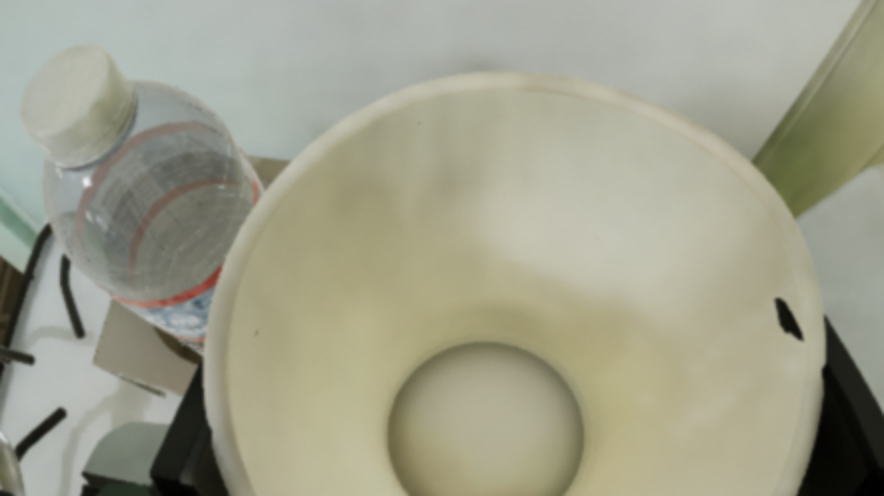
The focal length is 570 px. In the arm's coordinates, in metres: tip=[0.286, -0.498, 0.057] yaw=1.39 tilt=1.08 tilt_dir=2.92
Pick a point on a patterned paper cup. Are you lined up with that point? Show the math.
Patterned paper cup: at (557, 381)
Where the gripper would land if it went straight down: (490, 392)
Error right in the image ~ 0.020 m
Error up in the image ~ 0.004 m
Image right, in the arm's axes = (cos(yaw), sin(yaw)) = (cos(1.39), sin(1.39)) = (0.180, 0.984)
Image up, in the arm's axes = (-sin(yaw), cos(yaw)) = (-0.984, 0.180)
Move = error right * image right + error up * image up = 0.020 * (0.180, 0.984) + 0.004 * (-0.984, 0.180) = (0.000, 0.020) m
Target = tip + move = (0.286, -0.498) + (0.000, 0.020) = (0.286, -0.478) m
Length of the move = sqrt(0.000**2 + 0.020**2) = 0.02000 m
Lined up (within 0.02 m)? 0.02000 >= 0.02, so no
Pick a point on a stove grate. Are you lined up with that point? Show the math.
Stove grate: at (5, 355)
Where the gripper would land if it went straight down: (490, 392)
Error right in the image ~ -0.281 m
Error up in the image ~ 0.011 m
Image right, in the arm's axes = (cos(yaw), sin(yaw)) = (cos(1.39), sin(1.39)) = (0.180, 0.984)
Image up, in the arm's axes = (-sin(yaw), cos(yaw)) = (-0.984, 0.180)
Move = error right * image right + error up * image up = -0.281 * (0.180, 0.984) + 0.011 * (-0.984, 0.180) = (-0.061, -0.275) m
Target = tip + move = (0.286, -0.498) + (-0.061, -0.275) = (0.225, -0.773) m
Length of the move = sqrt((-0.061)**2 + (-0.275)**2) = 0.282 m
Lined up (within 0.02 m)? 0.282 >= 0.02, so no
